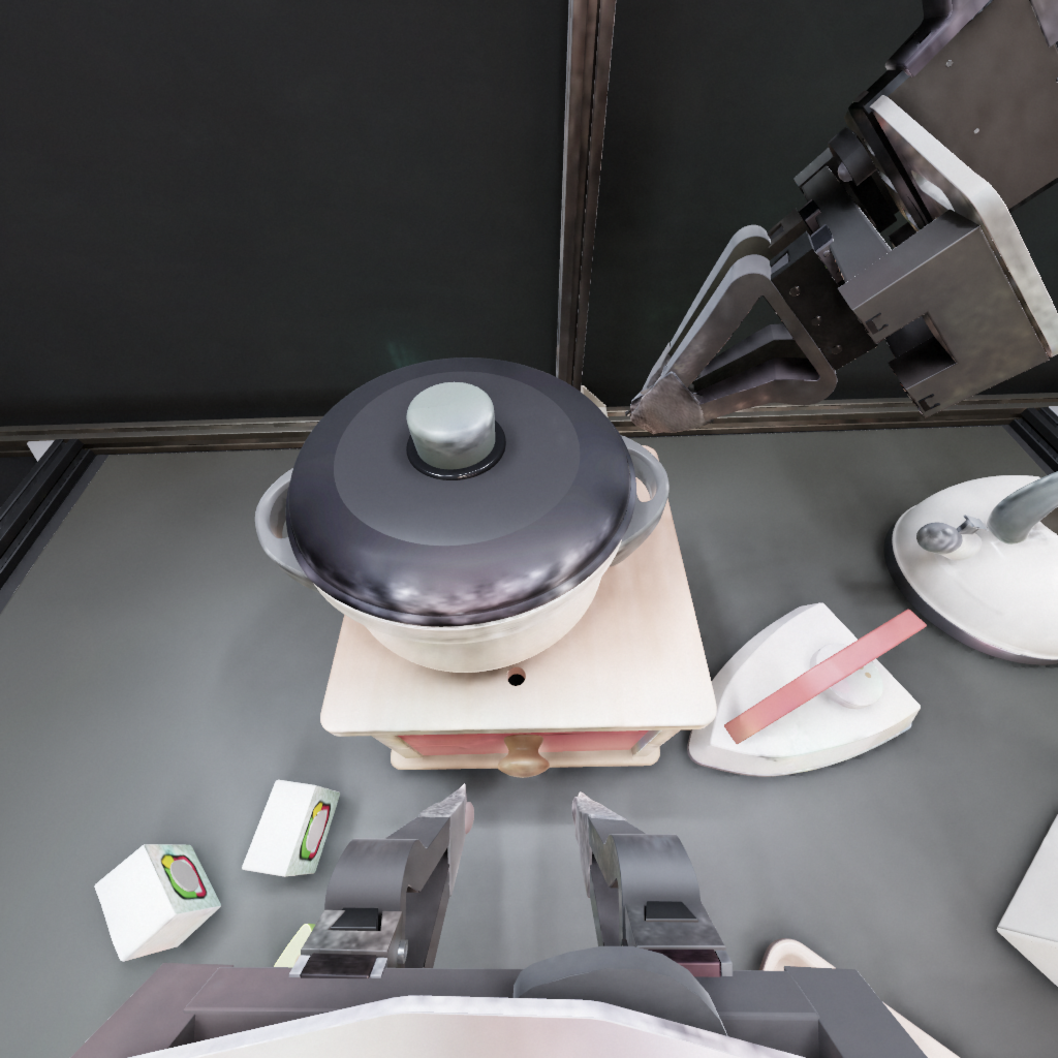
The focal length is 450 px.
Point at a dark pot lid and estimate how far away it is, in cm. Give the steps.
Pixel: (518, 486)
Edge pixels: (287, 492), (636, 492)
Apparent size = 636 − 287 = 349 px
Real size ≈ 11.0 cm
Depth = focal length × real size / apparent size = 450 × 11.0 / 349 = 14.2 cm
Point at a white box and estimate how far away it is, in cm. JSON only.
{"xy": [166, 900], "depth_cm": 19.8}
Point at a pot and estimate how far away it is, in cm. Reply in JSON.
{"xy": [446, 656], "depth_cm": 15.0}
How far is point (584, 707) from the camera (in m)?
0.171
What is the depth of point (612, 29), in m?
0.207
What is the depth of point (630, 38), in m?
0.225
